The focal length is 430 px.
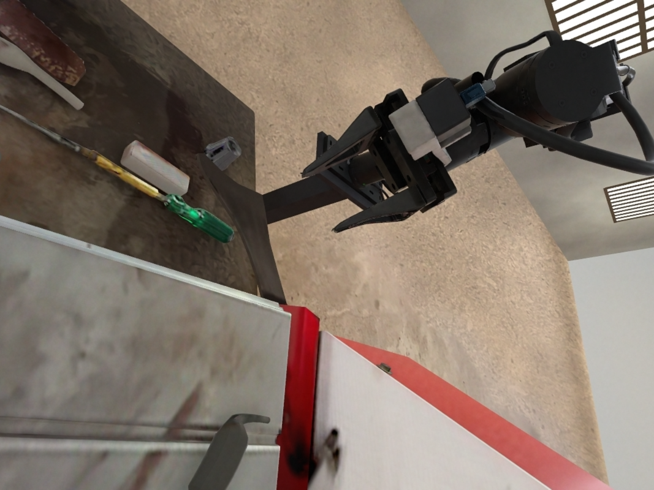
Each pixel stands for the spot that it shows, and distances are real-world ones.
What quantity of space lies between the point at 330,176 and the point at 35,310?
0.606 m

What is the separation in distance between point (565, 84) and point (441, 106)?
0.100 meters

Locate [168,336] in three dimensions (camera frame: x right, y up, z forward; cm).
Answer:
(-11.4, -6.6, 30.9)

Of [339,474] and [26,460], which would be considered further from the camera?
[339,474]

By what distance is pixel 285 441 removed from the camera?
42.2 cm

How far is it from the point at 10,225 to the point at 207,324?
145mm

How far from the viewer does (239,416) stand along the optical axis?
0.325 m

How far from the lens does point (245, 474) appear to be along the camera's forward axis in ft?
1.109

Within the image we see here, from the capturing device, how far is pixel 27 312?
0.798 ft

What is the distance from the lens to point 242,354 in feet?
1.180

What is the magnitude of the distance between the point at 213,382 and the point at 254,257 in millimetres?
151

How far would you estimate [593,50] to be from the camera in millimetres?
299

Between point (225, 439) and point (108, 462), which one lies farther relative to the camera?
point (225, 439)

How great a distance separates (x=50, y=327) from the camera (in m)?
0.251

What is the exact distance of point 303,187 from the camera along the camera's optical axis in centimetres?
92.8

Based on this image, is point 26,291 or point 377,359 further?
point 377,359

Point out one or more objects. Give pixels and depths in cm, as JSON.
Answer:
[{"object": "whitish rectangular block", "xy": [178, 180], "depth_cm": 63.2}, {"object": "reddish-brown block", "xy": [66, 65], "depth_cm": 55.1}, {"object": "dark grey curved strip", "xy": [249, 223], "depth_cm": 45.4}, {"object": "green handled screwdriver", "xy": [197, 218], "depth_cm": 64.1}]

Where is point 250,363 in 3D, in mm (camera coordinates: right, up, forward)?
(-65, -101, 365)
